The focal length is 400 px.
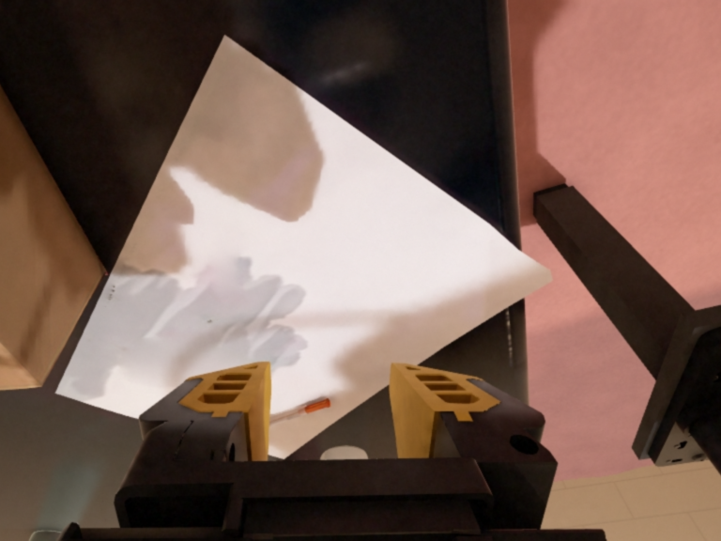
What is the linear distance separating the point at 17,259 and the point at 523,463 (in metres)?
0.191

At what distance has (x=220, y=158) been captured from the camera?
0.586ft

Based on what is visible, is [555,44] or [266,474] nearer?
[266,474]

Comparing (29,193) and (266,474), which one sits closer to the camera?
(266,474)

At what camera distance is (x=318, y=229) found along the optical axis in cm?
21.2

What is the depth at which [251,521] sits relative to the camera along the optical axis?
68 millimetres

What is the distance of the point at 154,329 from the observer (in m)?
0.250

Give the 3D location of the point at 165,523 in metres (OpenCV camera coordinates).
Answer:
(-0.040, 0.051, 0.078)

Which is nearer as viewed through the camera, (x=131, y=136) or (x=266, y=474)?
(x=266, y=474)

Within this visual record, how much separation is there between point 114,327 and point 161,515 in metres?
0.207

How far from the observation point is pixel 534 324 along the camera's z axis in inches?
28.36

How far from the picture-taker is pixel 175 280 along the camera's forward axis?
22.4cm

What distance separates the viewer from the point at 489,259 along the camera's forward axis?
24.0cm

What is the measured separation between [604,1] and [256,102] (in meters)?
0.400

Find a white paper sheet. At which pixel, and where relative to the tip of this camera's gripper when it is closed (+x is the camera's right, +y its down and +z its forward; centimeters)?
(268,164), offset (-3.1, -9.4, 2.0)

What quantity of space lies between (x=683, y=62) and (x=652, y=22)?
6.4 cm

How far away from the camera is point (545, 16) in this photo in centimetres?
41.1

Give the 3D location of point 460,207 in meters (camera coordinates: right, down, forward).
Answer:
(0.050, -0.032, 0.213)
